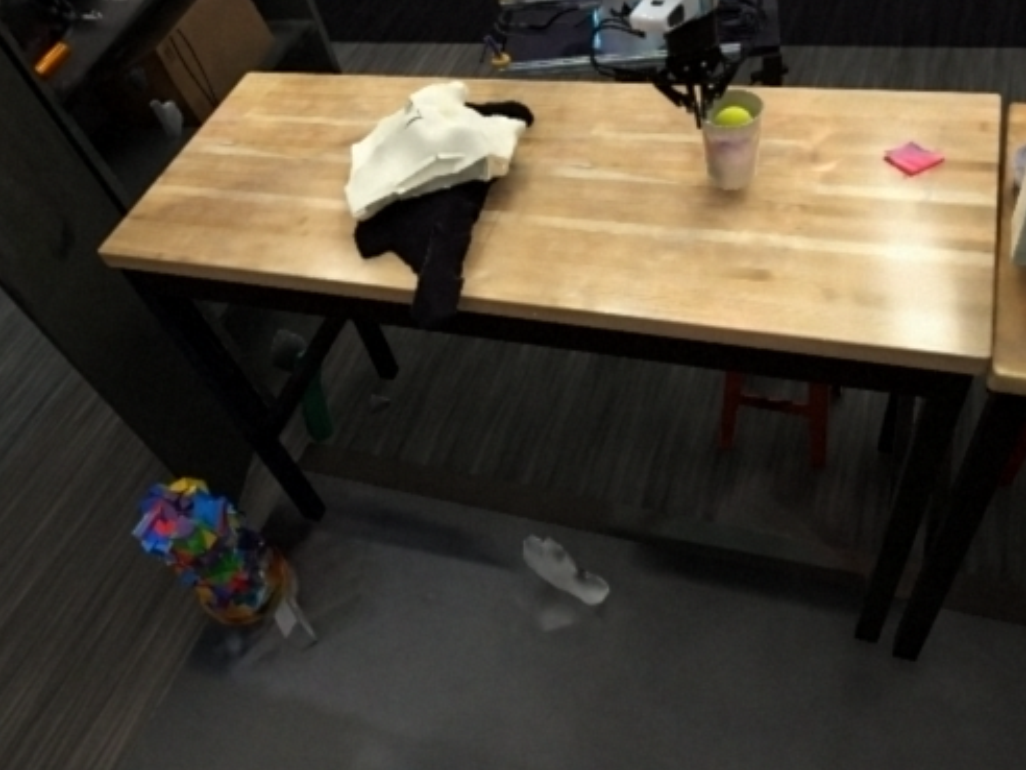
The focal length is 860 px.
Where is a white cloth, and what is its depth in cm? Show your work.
Pixel: (422, 147)
Opposite edges: (350, 167), (506, 118)
Span in the image = √((506 - 350)² + (167 - 118)²) = 164 px
True span ≈ 30.6 cm
Depth = focal length · true span / span in the image = 860 · 30.6 / 164 = 160.5 cm
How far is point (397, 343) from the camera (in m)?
2.827
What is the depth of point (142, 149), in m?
2.325
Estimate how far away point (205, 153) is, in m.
1.799
